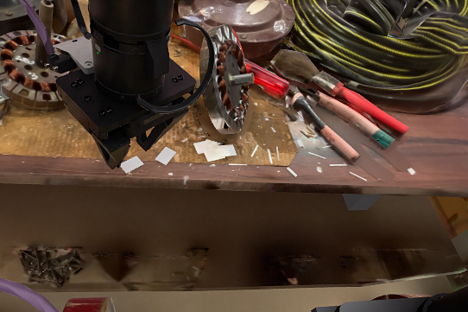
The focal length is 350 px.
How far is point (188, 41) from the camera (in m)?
0.557
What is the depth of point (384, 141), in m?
0.482
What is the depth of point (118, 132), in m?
0.292
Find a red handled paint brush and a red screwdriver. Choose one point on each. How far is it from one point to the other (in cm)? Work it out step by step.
Red handled paint brush: at (288, 60), depth ≈ 53.1 cm
Red screwdriver: at (273, 83), depth ≈ 50.6 cm
Difference in the image plane ≈ 5.2 cm
Depth difference = 53.1 - 50.6 = 2.5 cm
Total distance = √(difference in the image plane² + depth difference²) = √(5.2² + 2.5²) = 5.8 cm
